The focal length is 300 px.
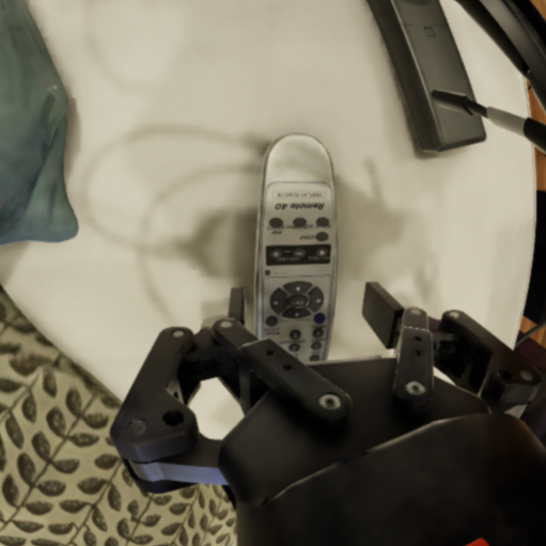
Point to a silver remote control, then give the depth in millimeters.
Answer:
(300, 237), 153 millimeters

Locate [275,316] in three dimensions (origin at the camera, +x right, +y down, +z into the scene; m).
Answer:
(0.001, 0.025, 0.170)

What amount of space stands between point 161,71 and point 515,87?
0.891 ft

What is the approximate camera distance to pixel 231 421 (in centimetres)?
22.6

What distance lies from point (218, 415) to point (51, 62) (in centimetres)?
27.4

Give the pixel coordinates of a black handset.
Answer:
[427,50]

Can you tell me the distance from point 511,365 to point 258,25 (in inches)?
7.73

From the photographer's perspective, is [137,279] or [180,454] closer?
[180,454]

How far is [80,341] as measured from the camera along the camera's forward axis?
0.18 meters

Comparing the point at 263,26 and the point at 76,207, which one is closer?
the point at 263,26

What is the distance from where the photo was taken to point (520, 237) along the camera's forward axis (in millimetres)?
208

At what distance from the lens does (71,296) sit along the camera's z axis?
0.17 meters

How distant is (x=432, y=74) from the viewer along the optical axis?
4.99 inches

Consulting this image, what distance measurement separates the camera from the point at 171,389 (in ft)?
0.28

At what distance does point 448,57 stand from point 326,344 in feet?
0.63

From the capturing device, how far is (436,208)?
180mm

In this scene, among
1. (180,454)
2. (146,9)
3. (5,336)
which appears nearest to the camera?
(180,454)

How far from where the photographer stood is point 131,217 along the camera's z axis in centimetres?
15.9

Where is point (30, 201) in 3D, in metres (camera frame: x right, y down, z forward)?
(-0.134, -0.040, 0.128)
